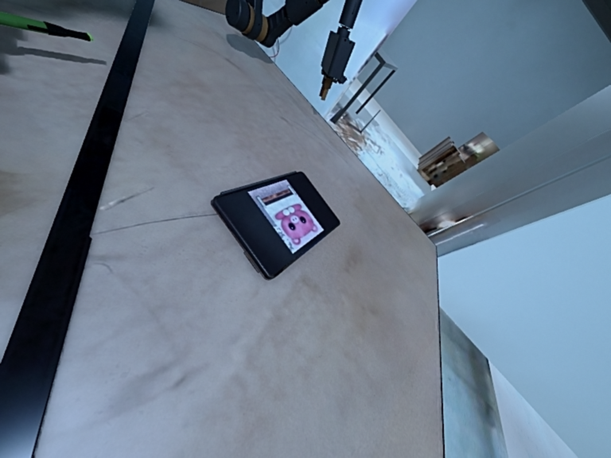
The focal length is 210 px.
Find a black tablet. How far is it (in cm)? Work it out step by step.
Pixel: (302, 216)
Edges: (251, 183), (303, 253)
Size in pixels = sqrt((303 - 251)^2 + (253 - 183)^2) = 87 px
Physical size: about 16.8 cm
Depth = focal length * physical size / size in pixels = 210 * 16.8 / 87 = 40.6 cm
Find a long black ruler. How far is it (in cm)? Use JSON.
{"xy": [18, 379], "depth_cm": 16.6}
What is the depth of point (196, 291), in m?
0.27
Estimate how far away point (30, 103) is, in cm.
26.3
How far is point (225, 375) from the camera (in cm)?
24.9
